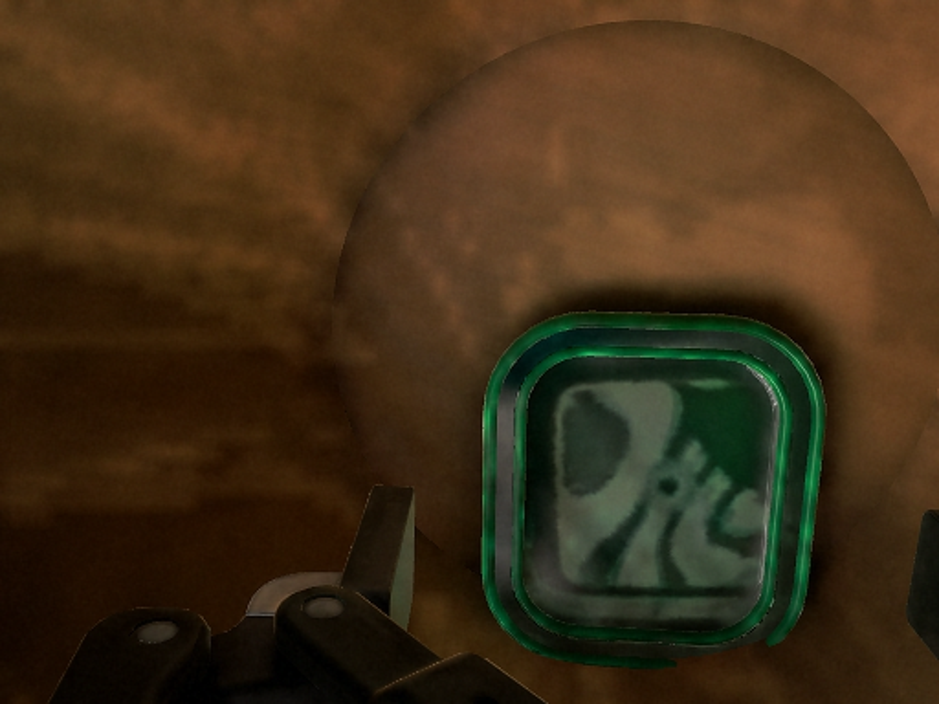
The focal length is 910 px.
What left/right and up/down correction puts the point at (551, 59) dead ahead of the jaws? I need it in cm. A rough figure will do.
left by 2, then up by 8

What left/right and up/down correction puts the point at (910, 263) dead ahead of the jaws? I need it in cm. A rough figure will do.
right by 6, then up by 4

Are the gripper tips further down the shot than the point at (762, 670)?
no

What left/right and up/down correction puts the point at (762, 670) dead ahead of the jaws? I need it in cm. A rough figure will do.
right by 4, then down by 6

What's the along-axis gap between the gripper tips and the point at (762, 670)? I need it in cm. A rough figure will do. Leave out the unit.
4

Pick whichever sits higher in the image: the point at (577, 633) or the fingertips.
the fingertips

